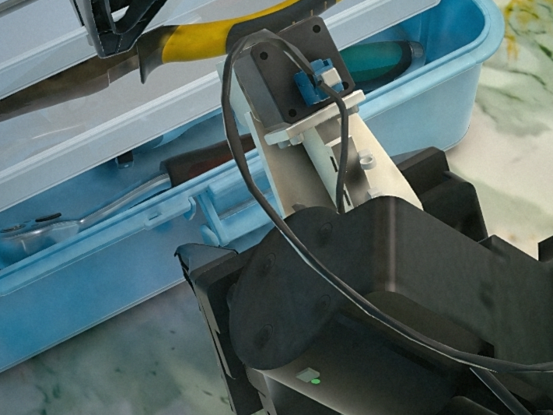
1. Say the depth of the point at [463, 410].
75.6 cm.
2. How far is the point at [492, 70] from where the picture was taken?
104.4 cm.
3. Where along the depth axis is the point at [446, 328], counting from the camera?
72.6 cm.
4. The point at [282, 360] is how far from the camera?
72.8 cm.
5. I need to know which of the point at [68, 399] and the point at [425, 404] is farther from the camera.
The point at [68, 399].
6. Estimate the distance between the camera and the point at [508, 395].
72.6 cm.
